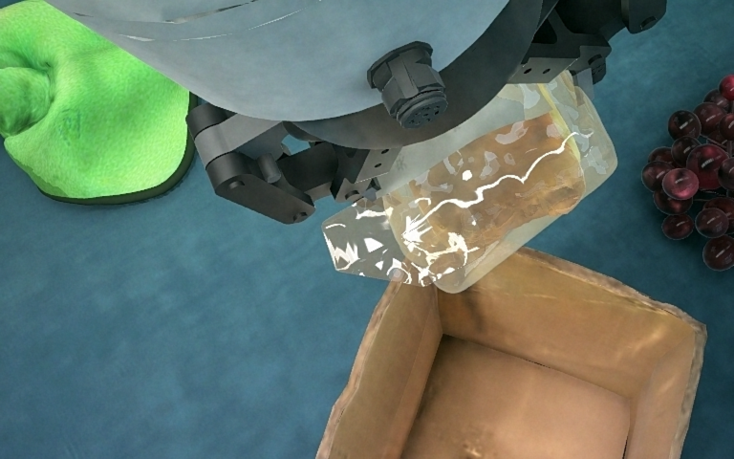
How much distance separates the camera from the dark red grapes @ (673, 190)?
Answer: approx. 480 mm
is point (140, 229) nearer to camera compared to point (302, 16)
Answer yes or no.
Answer: no
Point (343, 100) and point (387, 414): which one is nearer to the camera?
Answer: point (343, 100)
Is point (295, 36) less than 200 mm out from the lens? Answer yes or no.
Answer: yes
distance camera point (283, 310)
Answer: approx. 530 mm
In the actual world, point (302, 16) is how far from the dark red grapes @ (673, 190)?
Answer: approx. 421 mm
What distance is point (125, 36) from the camera at?
Answer: approx. 113 mm
